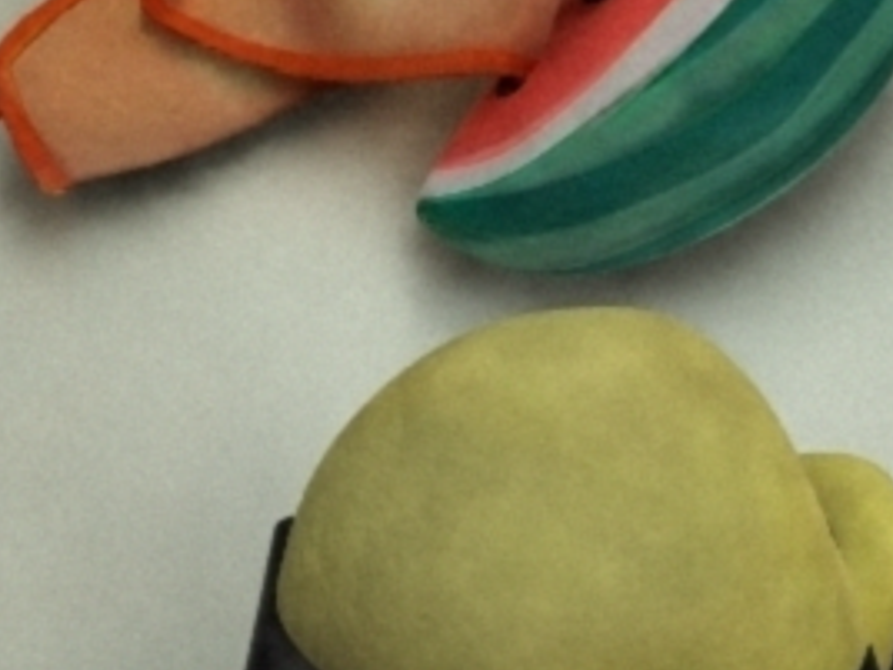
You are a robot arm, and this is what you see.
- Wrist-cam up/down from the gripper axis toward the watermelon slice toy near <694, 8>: up
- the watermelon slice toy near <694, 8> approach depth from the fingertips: 16.4 centimetres
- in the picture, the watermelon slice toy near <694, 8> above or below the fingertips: above
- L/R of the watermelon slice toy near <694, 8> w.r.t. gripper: right
